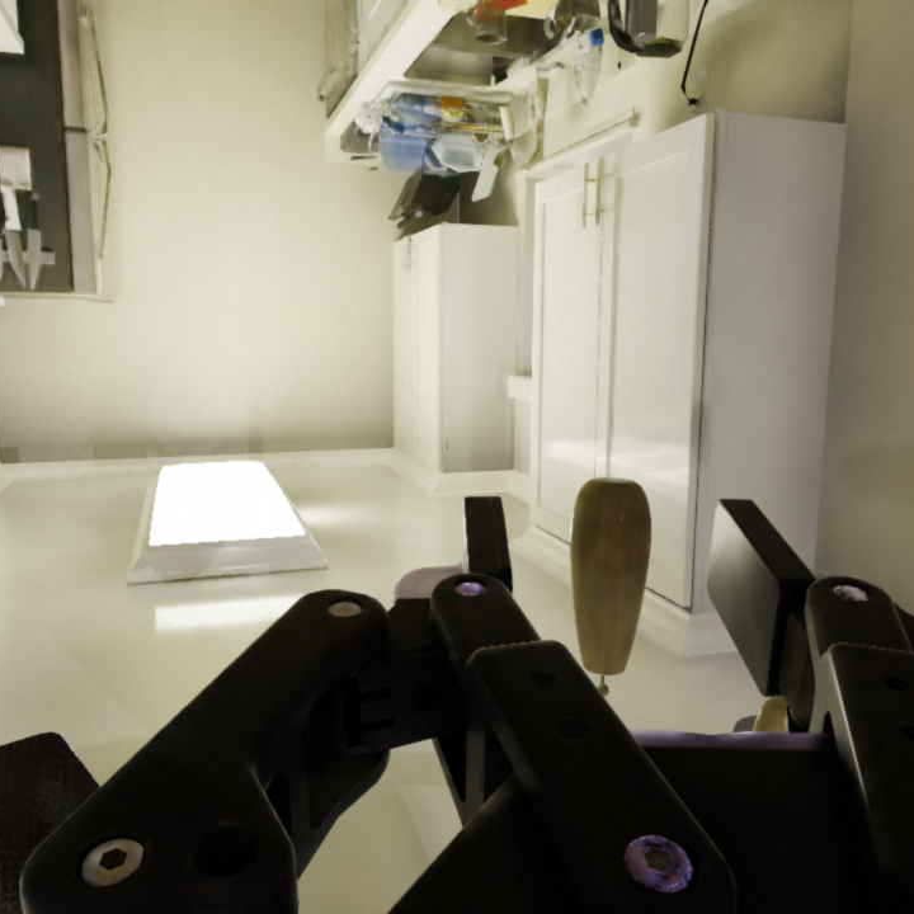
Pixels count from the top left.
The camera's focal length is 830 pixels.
Q1. Must the jaws be moved left so they line up with point (776, 714)? (yes/no)
A1. no

Q2. Along the tool's pointing axis, how far past the tip is point (776, 714) (millimeters)?
A2. Roughly 18 mm ahead of the tips.

Q3. Vertical offset of point (776, 714) w.r.t. gripper axis, gripper frame. Use millimeters.
A3. Moving 56 mm down aligns it.

